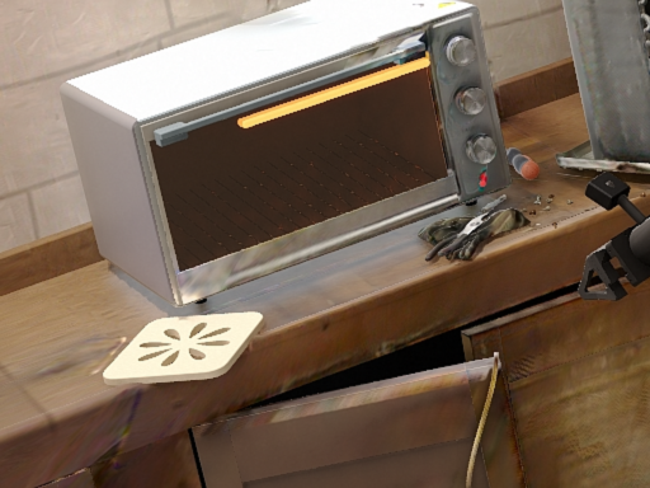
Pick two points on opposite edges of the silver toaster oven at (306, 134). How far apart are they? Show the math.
Physical size ≈ 62.5 cm
Edges: (87, 207), (489, 75)
Size in the image = sqrt((489 - 87)^2 + (207 - 75)^2) = 423 px
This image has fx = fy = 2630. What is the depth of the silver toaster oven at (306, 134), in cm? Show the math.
Distance = focal length * physical size / size in the image = 2630 * 62.5 / 423 = 388.6 cm
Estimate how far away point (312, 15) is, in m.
3.953
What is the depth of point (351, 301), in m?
3.680
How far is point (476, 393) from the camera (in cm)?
361.1
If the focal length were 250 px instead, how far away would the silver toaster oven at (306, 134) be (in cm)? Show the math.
Distance = focal length * physical size / size in the image = 250 * 62.5 / 423 = 36.9 cm
